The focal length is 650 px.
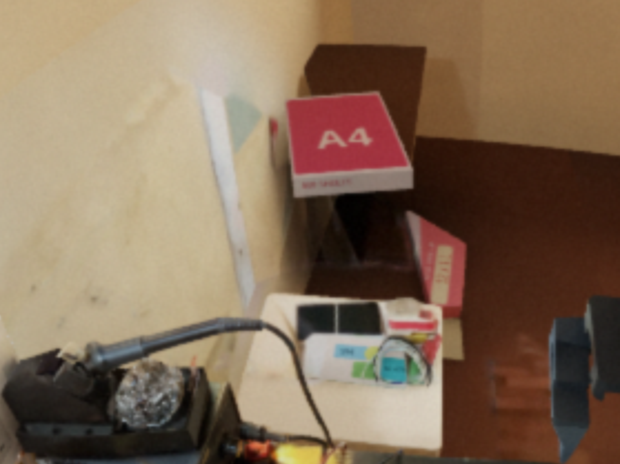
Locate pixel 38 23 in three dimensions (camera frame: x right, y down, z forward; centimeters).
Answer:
(-27.0, -22.2, 60.4)

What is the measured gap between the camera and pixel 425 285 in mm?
1887

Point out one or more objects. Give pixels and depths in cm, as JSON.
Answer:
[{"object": "soldering iron stand", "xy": [81, 407], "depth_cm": 48.8}]

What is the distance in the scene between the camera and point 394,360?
109.4cm

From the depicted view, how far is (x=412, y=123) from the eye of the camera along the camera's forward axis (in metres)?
1.430

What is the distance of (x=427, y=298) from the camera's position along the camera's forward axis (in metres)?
1.847

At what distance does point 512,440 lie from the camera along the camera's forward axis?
1.465 metres

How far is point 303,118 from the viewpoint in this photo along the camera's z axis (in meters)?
1.381

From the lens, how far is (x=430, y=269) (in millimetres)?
1942

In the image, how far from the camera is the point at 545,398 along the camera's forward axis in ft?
5.142

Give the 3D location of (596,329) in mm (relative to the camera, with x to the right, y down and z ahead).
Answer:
(150, 47, 314)

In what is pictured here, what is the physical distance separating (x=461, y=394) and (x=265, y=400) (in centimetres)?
73.7
